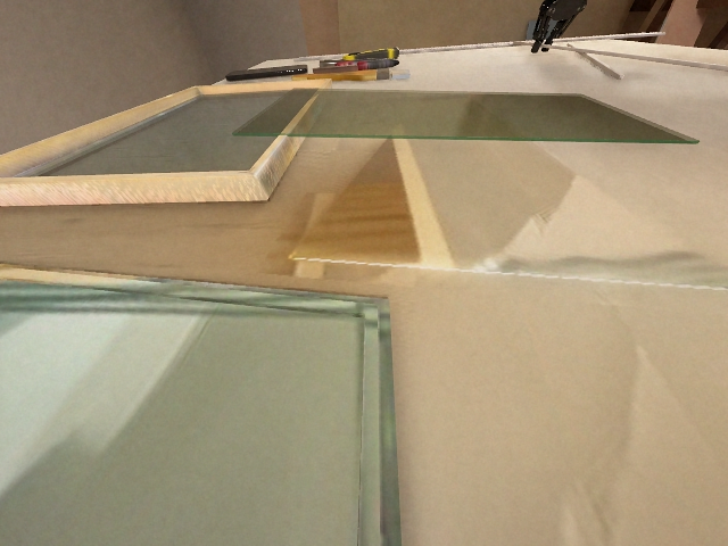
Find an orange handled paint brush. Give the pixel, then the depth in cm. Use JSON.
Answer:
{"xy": [370, 73], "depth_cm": 39.0}

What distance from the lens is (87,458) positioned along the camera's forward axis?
0.050m

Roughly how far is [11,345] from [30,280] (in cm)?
4.3

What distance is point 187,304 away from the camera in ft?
0.255

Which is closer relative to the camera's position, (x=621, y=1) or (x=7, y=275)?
(x=7, y=275)

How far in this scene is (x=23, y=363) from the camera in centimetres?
6.6

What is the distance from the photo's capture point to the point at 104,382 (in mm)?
61

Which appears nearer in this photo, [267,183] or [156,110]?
[267,183]

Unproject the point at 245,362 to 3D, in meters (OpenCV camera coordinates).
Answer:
(-0.034, 0.025, 0.063)

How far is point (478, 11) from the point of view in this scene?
107.1 centimetres

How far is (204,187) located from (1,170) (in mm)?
181

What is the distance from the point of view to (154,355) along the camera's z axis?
66 millimetres

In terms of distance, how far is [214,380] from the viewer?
0.060 m

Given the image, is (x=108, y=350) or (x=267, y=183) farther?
(x=267, y=183)

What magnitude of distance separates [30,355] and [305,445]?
0.301 feet

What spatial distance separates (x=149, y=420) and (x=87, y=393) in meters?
0.023

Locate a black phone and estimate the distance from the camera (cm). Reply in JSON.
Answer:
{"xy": [284, 72], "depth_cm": 45.9}

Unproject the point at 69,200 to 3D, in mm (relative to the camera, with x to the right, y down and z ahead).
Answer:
(-189, -46, 142)

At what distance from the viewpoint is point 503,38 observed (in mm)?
1114
